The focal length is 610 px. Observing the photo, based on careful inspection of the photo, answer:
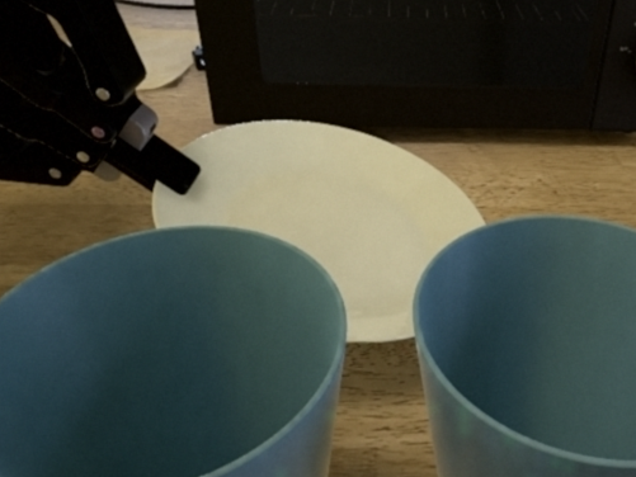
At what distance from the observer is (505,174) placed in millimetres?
438

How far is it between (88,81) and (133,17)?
0.52m

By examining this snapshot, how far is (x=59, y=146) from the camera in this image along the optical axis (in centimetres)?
30.2

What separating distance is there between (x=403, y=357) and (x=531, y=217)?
0.14 meters

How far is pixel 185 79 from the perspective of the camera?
1.982 feet

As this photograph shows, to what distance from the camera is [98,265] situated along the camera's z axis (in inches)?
7.18

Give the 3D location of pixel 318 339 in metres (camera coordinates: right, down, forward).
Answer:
(0.001, 0.029, 0.176)

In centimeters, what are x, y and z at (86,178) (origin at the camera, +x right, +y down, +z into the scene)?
(-15.7, -4.1, 46.7)

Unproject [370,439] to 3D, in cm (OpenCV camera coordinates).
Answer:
(2.4, 9.0, 26.6)

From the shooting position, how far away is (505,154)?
0.46 meters

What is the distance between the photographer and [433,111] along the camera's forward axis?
461mm

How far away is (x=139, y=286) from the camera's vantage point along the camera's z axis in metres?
0.19

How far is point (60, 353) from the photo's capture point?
180mm

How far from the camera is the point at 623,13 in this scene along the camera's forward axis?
16.11 inches
